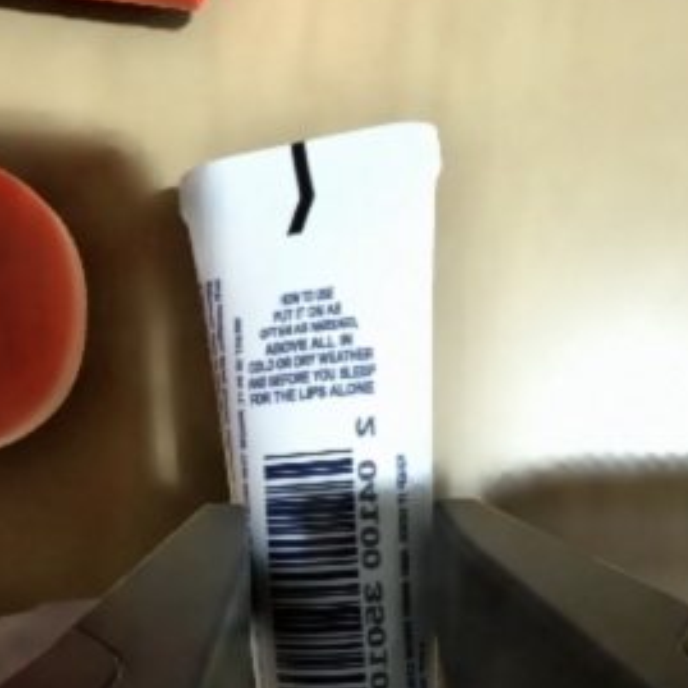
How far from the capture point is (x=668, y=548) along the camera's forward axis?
0.137m

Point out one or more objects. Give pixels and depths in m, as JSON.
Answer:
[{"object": "white tube", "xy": [341, 328], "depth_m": 0.108}]

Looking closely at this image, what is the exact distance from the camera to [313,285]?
110 millimetres

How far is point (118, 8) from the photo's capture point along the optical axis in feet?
0.449

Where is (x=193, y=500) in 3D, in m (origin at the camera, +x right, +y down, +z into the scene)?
(-0.019, 0.020, 0.134)

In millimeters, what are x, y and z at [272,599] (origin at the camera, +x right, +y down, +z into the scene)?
(-7, 25, 105)

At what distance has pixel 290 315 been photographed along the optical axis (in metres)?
0.110

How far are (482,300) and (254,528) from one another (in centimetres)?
4.6

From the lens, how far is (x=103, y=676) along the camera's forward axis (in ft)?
0.214

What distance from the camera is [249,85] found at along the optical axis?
0.451 ft

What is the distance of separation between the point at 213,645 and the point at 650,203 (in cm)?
9.0

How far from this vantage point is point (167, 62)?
0.449ft

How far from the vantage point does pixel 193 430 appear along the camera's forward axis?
134mm

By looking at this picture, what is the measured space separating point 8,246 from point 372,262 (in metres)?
0.039
